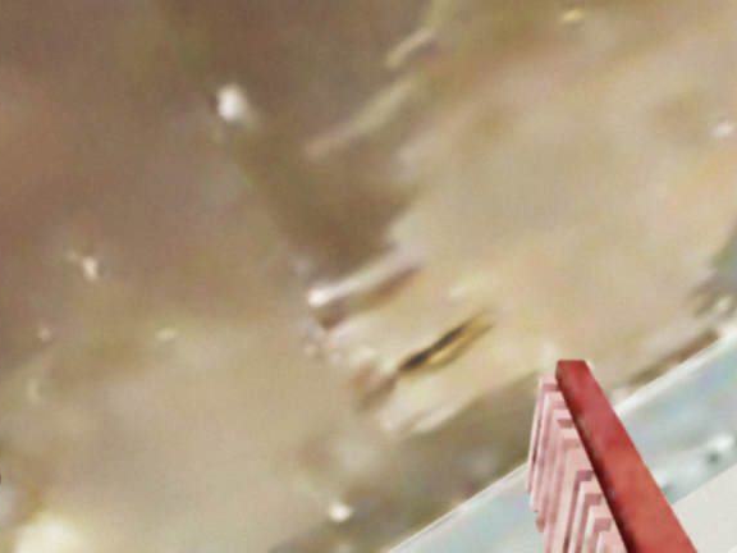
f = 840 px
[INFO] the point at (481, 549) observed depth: 232mm.
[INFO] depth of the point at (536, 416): 122mm.
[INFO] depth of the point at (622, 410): 230mm.
